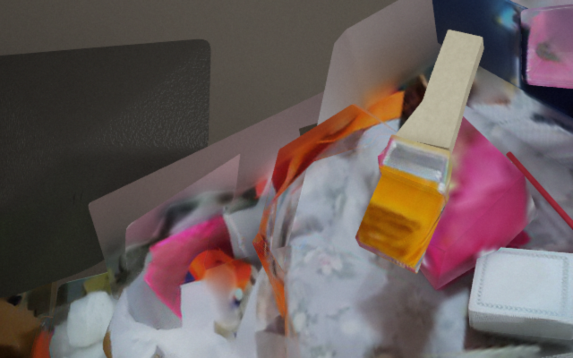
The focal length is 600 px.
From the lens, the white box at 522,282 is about 35.8 centimetres away.
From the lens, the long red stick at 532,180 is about 42.5 centimetres away.
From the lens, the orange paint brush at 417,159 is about 34.1 centimetres away.
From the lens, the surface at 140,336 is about 65.1 centimetres away.
